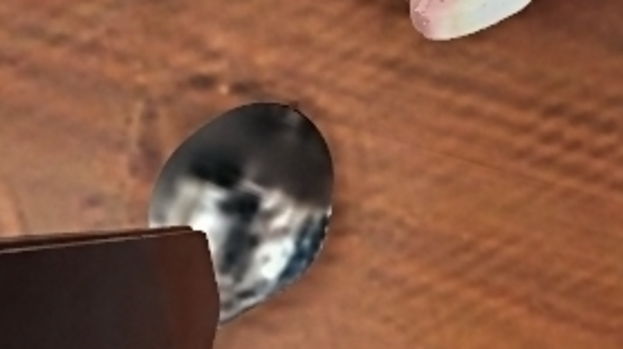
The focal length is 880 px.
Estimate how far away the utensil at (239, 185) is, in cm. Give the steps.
Real size ≈ 3.3 cm
Edges: (200, 127), (300, 276)
Size in the image = √((300 - 200)² + (276 - 127)²) = 179 px
Distance from the camera = focal length × real size / size in the image = 880 × 3.3 / 179 = 16.2 cm
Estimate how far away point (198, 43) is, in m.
0.173
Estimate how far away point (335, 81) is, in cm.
17.3
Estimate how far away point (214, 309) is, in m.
0.090
